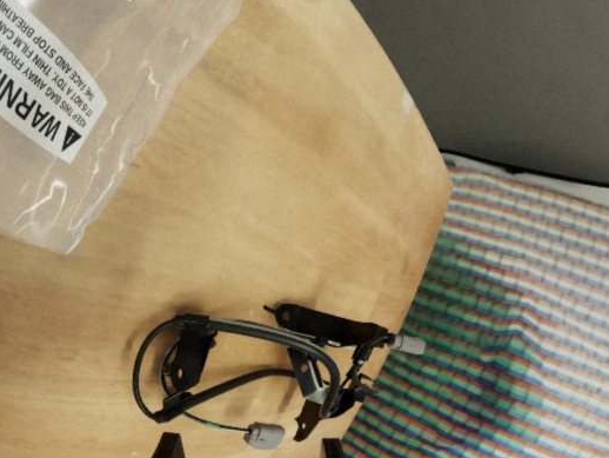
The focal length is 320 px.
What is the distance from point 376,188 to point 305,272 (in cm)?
12.6

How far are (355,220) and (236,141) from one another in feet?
0.545

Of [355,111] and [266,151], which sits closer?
[266,151]

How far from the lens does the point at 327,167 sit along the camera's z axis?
10.78 inches

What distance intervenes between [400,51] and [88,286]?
2.271 ft

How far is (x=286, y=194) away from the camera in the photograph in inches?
9.68

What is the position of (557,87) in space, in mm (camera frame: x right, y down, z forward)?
(503, -268, 454)

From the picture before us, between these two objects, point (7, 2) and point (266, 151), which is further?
point (266, 151)

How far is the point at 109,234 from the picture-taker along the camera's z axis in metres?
0.154

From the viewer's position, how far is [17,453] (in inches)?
4.64

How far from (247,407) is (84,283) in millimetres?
210

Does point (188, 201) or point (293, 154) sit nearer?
point (188, 201)

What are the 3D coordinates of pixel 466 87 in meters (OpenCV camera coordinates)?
(0.363, -0.307, 0.607)

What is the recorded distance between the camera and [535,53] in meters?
0.419

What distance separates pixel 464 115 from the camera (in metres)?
0.700

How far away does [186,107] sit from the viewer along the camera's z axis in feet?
0.552

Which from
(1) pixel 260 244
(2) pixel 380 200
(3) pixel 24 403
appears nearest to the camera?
(3) pixel 24 403

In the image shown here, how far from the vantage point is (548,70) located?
0.433 m

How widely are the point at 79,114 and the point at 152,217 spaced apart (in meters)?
0.100

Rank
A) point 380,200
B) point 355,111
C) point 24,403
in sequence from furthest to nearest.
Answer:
point 380,200 → point 355,111 → point 24,403

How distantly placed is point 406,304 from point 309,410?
273 mm

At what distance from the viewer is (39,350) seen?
131 mm

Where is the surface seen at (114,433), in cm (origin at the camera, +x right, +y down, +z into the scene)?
(-13.8, 15.5, 17.8)
